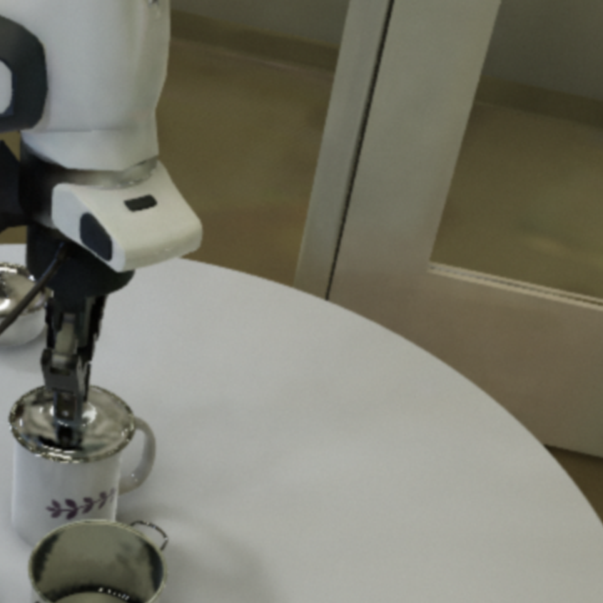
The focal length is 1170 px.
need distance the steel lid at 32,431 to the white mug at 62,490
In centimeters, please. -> about 4.9 cm
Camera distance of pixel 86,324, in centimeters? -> about 79.6 cm
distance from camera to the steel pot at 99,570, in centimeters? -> about 86.2 cm
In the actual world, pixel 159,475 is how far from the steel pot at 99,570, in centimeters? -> about 14.4 cm
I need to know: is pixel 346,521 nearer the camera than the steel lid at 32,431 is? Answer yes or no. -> no
